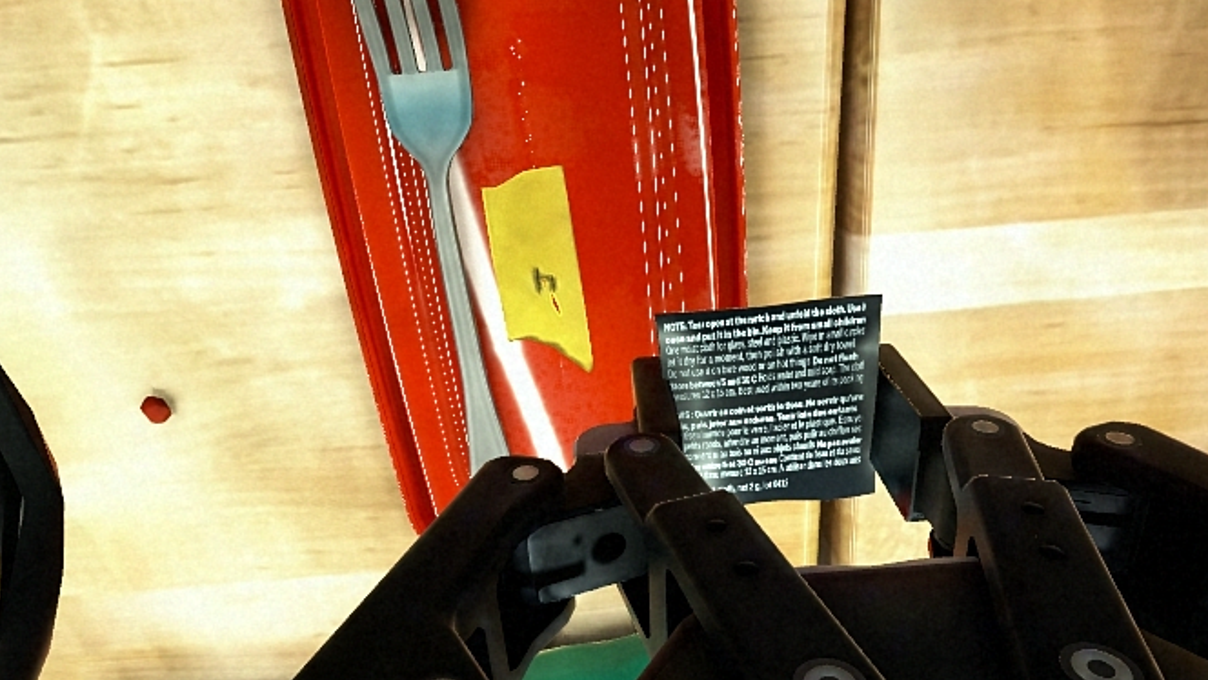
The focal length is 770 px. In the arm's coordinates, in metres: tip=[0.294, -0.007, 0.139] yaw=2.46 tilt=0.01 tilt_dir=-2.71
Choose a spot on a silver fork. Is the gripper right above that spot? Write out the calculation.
Silver fork: at (426, 122)
Where the gripper would land: (714, 296)
Offset right in the picture ≈ -0.078 m
Offset up in the picture ≈ 0.054 m
Picture right, in the arm's axes = (cos(yaw), sin(yaw)) = (cos(2.46), sin(2.46)) = (-0.777, 0.630)
Picture up, in the arm's axes = (-sin(yaw), cos(yaw)) = (-0.630, -0.777)
Move = offset right × picture right + offset up × picture up = -0.078 × (-0.777, 0.630) + 0.054 × (-0.630, -0.777) = (0.027, -0.091) m
Goal = tip + move = (0.294, -0.007) + (0.027, -0.091) = (0.321, -0.098) m
Distance to move = √(0.027² + (-0.091)²) = 0.095 m
Lined up (within 0.02 m)? 0.095 ≥ 0.02, so no
